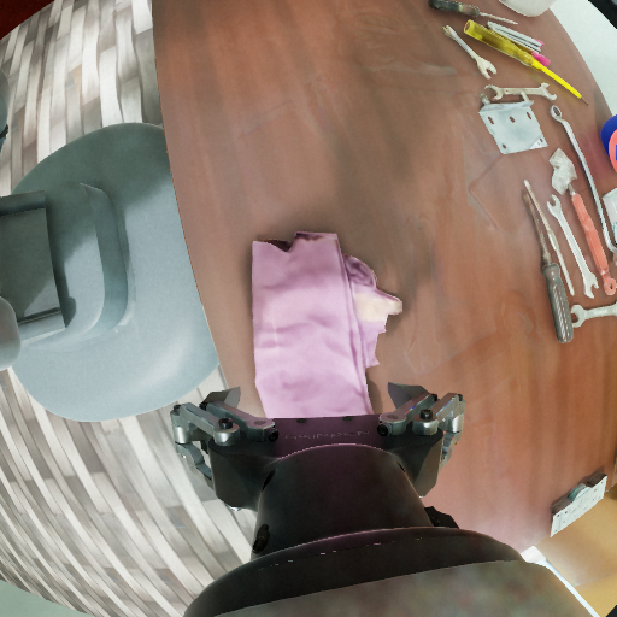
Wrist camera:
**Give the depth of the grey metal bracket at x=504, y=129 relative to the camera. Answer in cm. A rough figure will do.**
I'd estimate 25 cm.

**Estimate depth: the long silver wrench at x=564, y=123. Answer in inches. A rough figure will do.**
It's roughly 10 in from the lens.

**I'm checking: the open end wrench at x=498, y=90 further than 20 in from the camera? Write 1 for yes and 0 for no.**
0

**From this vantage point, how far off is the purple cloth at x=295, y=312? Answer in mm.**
Maybe 247 mm.

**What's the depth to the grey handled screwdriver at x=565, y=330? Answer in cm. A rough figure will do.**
Approximately 25 cm.

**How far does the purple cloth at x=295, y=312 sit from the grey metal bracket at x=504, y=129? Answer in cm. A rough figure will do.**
Estimated: 29 cm.

